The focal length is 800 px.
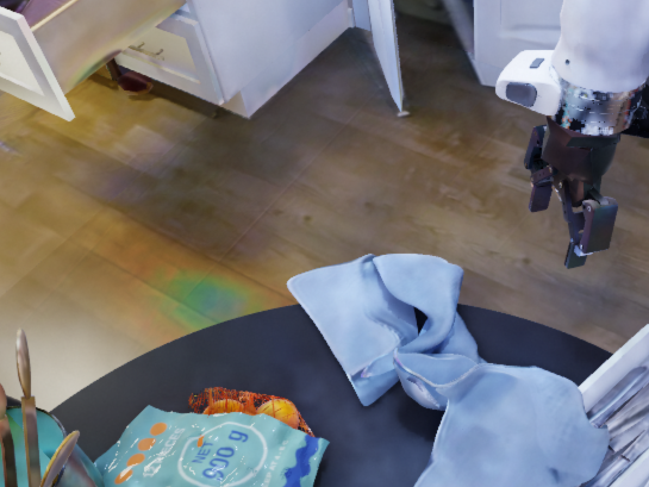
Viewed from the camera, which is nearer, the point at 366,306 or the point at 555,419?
the point at 555,419

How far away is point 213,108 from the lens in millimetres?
2560

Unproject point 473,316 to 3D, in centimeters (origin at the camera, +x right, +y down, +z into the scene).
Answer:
(18.7, 9.1, 99.2)

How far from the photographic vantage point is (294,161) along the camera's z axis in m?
2.337

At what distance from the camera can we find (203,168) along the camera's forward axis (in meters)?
2.378

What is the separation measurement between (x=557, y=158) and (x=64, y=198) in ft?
6.218

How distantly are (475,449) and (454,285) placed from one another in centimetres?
23.9

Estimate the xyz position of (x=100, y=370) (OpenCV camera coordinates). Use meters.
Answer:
(-0.537, 0.307, 1.947)

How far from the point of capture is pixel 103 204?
2342 mm

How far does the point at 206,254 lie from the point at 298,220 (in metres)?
0.260

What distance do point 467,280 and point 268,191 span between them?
2.129ft

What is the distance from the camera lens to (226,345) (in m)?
1.024

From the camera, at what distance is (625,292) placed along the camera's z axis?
1.848 m

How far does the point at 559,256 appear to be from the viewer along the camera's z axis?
195.0cm

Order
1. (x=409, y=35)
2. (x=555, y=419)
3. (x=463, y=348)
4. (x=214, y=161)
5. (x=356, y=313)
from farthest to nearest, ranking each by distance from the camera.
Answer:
1. (x=409, y=35)
2. (x=214, y=161)
3. (x=356, y=313)
4. (x=463, y=348)
5. (x=555, y=419)

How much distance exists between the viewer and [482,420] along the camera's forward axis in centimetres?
82.5

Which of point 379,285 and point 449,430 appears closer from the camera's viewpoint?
point 449,430
